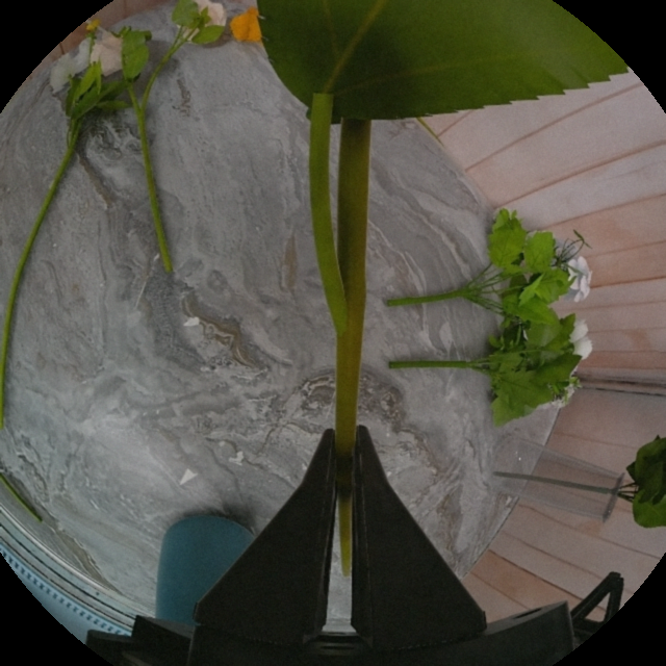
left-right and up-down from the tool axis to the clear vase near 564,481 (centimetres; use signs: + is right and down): (27, 18)
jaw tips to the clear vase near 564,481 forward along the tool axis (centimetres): 4
